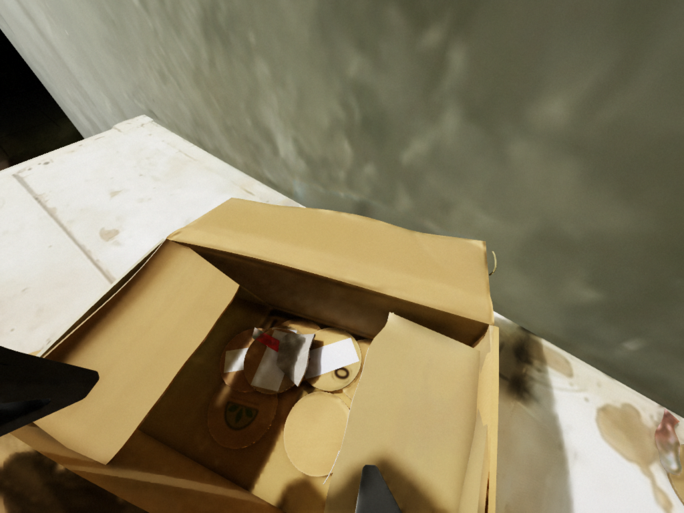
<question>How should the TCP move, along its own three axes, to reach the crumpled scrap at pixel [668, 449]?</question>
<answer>right by 242mm, down by 84mm, forward by 99mm</answer>
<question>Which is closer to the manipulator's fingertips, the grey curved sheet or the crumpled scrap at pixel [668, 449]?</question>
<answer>the grey curved sheet</answer>
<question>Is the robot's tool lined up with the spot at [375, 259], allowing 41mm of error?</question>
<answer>no</answer>
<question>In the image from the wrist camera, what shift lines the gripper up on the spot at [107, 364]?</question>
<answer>left by 154mm, up by 4mm</answer>
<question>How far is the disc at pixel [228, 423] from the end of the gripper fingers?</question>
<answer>162mm</answer>
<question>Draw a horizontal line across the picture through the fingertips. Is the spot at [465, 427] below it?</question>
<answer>no</answer>
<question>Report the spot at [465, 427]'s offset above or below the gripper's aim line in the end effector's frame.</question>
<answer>down by 18mm</answer>
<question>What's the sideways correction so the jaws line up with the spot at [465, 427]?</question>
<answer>right by 56mm</answer>
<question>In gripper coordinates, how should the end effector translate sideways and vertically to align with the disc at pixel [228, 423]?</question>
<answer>left by 100mm, down by 69mm</answer>
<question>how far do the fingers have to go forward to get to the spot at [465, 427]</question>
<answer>45mm</answer>
